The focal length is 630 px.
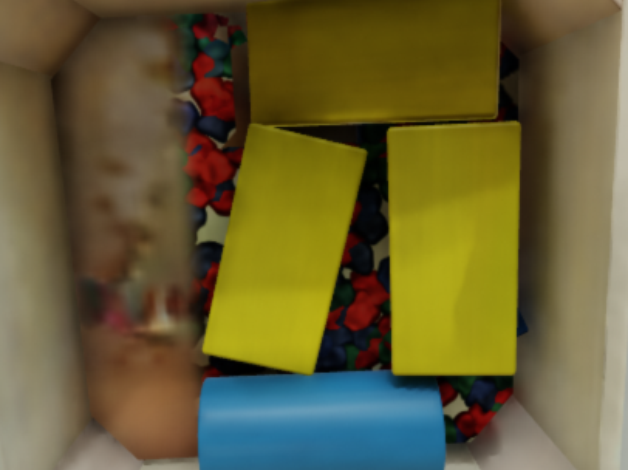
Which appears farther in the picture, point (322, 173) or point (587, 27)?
point (322, 173)

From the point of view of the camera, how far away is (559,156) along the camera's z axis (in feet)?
0.48

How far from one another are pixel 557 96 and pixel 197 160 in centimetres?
9.0

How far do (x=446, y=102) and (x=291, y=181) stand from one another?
0.04m

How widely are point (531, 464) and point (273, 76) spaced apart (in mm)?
115

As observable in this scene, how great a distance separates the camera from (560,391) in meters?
0.15

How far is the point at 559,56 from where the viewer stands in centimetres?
14.5

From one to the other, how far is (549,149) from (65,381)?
0.440ft

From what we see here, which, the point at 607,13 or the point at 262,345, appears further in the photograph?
the point at 262,345

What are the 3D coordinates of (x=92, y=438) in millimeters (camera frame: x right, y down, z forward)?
(-62, 57, 172)

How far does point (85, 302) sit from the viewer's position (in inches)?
6.83

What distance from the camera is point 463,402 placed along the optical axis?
180 millimetres

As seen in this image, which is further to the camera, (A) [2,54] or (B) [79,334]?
(B) [79,334]

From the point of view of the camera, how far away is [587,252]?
13.2cm

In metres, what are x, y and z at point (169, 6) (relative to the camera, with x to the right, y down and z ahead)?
(-0.035, -0.055, 0.159)

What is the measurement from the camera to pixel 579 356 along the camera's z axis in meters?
0.14

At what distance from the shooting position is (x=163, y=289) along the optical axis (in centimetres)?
17.4
